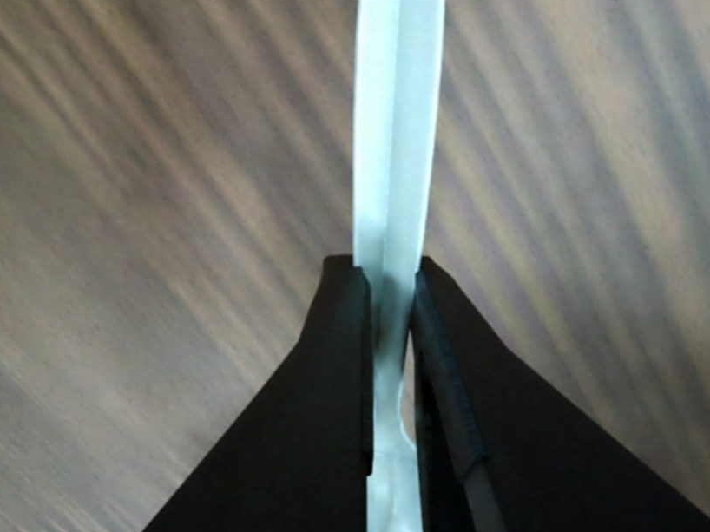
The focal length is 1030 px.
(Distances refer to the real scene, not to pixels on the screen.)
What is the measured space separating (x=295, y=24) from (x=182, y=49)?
2.2 centimetres

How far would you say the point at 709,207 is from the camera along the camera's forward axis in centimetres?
22.0

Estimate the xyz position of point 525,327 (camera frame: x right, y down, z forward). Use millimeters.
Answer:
(39, 14, 236)

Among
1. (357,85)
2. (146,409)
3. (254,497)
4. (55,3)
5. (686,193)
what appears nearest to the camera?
(254,497)

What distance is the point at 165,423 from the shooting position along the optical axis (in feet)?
0.813

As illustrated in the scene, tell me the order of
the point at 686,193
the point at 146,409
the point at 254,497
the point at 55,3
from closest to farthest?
the point at 254,497
the point at 55,3
the point at 686,193
the point at 146,409

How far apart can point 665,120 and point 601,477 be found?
0.406 ft

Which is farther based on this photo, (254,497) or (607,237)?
(607,237)

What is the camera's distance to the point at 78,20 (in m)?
0.189

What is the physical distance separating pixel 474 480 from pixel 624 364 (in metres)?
0.144

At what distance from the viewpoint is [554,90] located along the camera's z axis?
20.2cm

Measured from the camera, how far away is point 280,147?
206 mm

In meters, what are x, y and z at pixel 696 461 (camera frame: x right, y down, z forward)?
(0.086, 0.049, 0.264)

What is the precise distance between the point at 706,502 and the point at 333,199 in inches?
5.34

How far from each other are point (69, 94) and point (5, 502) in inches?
4.62

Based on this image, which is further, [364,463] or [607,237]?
[607,237]

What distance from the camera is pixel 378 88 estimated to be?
13.7 centimetres

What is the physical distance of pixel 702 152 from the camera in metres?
0.212

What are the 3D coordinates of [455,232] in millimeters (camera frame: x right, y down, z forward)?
(21, -7, 220)

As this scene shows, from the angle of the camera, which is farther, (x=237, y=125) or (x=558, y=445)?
(x=237, y=125)

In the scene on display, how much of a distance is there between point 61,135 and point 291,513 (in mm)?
131

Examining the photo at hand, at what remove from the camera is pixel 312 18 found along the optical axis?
0.191m

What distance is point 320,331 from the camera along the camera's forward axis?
130mm
